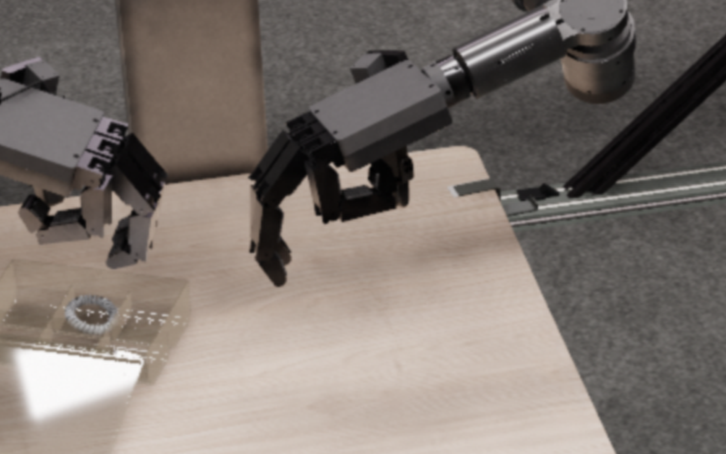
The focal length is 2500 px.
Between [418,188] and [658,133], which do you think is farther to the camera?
[658,133]

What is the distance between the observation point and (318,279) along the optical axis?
244.2 cm

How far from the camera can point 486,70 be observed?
2203mm

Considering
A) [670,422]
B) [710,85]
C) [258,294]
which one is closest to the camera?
[258,294]

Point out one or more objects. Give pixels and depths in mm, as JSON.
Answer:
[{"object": "clear plastic compartment organizer", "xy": [59, 383], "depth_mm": 2263}]

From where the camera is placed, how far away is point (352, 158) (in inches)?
85.40

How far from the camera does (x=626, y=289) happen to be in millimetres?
3516

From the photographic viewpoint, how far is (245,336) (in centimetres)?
236.6

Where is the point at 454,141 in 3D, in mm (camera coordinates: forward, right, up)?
(3871, 141, 131)

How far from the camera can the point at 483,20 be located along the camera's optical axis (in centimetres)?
420.2

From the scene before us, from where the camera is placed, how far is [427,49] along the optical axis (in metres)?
4.124

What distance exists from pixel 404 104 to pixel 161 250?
42.1 cm

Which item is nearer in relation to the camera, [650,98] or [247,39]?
[247,39]

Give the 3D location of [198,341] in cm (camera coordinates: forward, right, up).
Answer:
(236.1, -15.5, -10.8)

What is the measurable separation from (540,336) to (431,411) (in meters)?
0.152

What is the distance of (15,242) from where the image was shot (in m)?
2.518

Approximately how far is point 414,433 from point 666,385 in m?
1.151

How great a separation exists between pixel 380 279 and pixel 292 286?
85 millimetres
